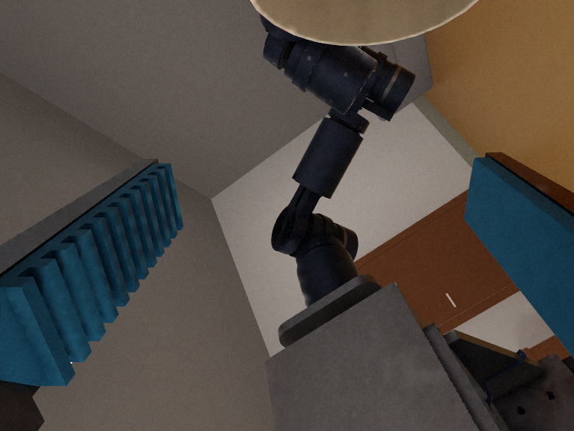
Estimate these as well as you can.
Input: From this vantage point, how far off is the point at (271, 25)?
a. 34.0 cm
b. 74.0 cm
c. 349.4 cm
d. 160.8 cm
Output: a. 34.0 cm
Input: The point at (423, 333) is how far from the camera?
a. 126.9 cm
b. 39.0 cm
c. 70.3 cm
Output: b. 39.0 cm
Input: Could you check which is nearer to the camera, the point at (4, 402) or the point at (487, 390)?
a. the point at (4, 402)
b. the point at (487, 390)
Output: a. the point at (4, 402)
